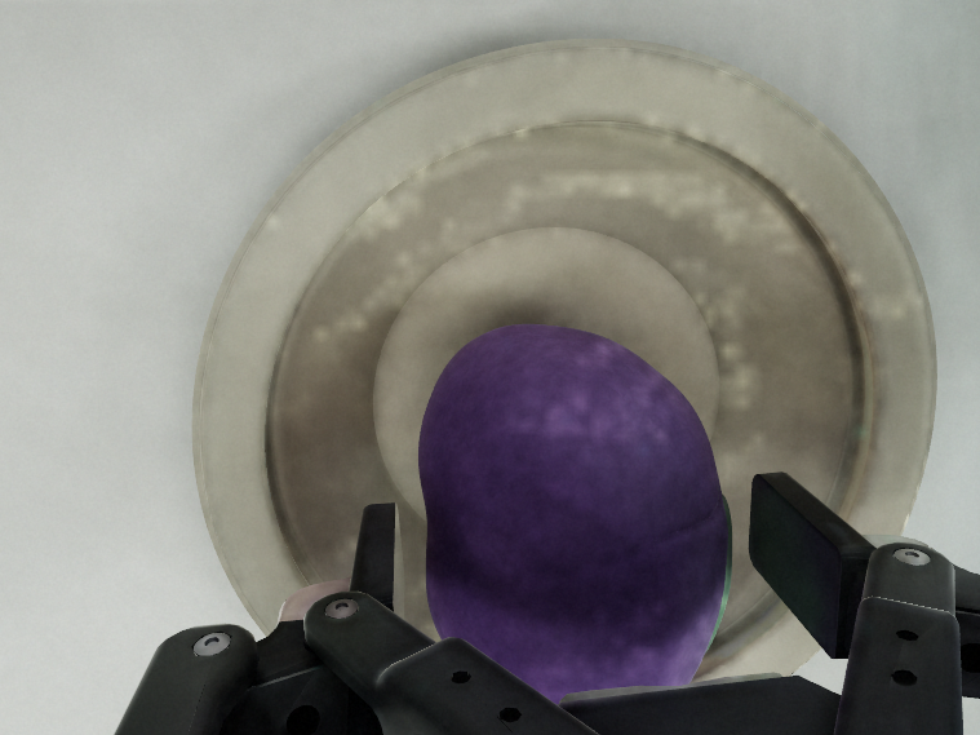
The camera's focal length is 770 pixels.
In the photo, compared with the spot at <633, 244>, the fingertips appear lower.
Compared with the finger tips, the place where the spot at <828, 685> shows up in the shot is lower.
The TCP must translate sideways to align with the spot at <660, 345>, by 0.029 m right.
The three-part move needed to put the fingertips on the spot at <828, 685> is 0.088 m right, 0.075 m down and 0.028 m forward.
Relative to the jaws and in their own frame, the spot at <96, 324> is 0.108 m left, 0.038 m up and 0.030 m forward.
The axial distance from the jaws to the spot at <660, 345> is 0.030 m.
